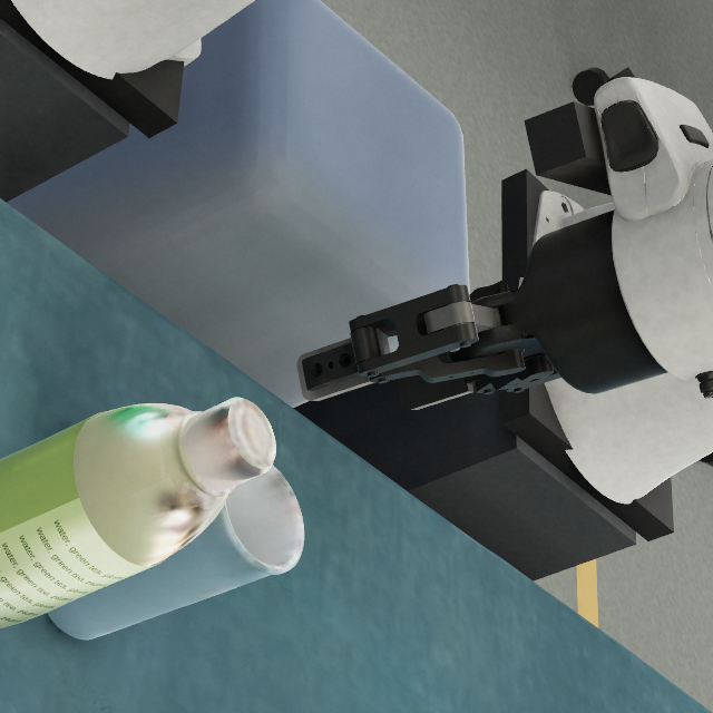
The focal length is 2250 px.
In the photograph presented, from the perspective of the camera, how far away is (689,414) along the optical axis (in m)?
1.41

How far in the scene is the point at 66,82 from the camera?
117.0 cm

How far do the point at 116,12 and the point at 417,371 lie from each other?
268 mm

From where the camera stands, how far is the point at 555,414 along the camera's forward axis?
4.704 ft

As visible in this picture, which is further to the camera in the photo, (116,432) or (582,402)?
(582,402)

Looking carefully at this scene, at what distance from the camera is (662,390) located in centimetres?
141.1

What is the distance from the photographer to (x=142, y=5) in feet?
3.72

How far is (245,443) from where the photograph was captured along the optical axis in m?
0.82

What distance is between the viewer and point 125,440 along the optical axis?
82.5 centimetres

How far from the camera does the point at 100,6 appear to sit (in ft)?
3.71

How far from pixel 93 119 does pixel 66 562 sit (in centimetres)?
40.2

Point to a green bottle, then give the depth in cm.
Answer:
(130, 484), 82.0 cm

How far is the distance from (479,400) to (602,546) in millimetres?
138

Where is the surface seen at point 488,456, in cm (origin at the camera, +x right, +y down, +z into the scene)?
(8.4, 6.3, 143.3)

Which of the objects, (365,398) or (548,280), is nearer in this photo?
(548,280)

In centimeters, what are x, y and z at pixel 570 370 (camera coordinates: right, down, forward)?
(9.3, 0.6, 97.6)

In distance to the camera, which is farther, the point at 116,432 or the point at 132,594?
the point at 132,594

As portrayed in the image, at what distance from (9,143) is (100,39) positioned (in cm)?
9.4
